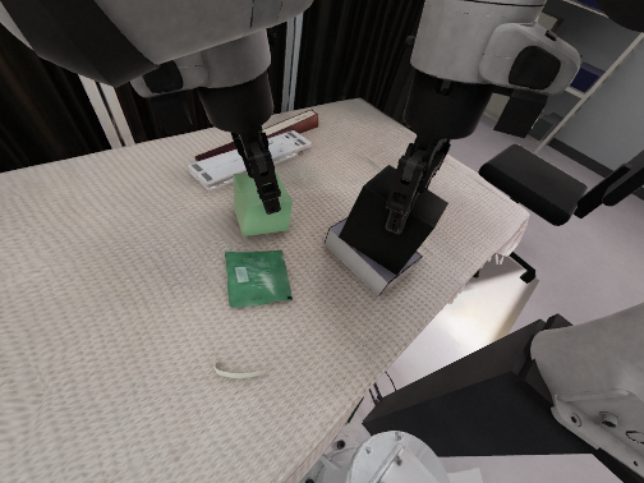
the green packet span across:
3in
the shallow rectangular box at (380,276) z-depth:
16in
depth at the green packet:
16in
